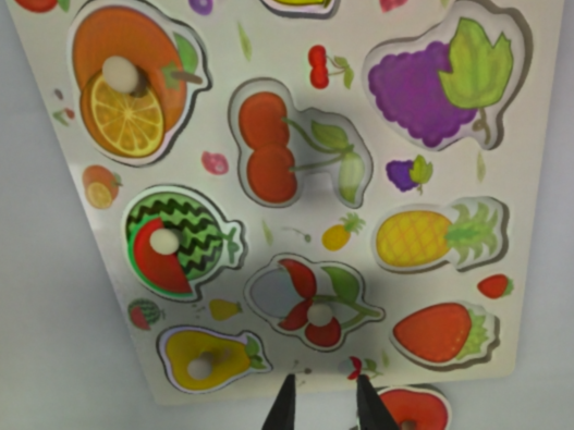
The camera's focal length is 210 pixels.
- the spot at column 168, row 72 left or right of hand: Left.
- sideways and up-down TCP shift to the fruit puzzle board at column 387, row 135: Right: 28mm, up: 105mm.
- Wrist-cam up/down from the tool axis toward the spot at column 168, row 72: Up.
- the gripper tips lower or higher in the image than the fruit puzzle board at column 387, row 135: Lower.
